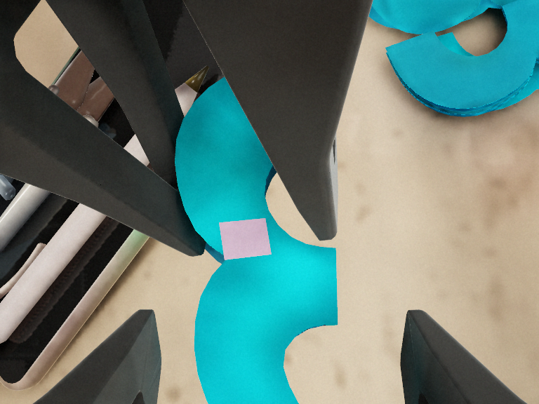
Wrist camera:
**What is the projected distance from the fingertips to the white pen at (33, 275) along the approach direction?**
~8.9 cm

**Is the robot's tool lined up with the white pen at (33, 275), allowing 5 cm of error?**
no

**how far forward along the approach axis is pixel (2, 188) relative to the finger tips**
~11.8 cm

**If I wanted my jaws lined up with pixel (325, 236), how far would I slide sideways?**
right 0.9 cm

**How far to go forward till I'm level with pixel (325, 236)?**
~1.2 cm

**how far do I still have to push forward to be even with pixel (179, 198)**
~1.7 cm

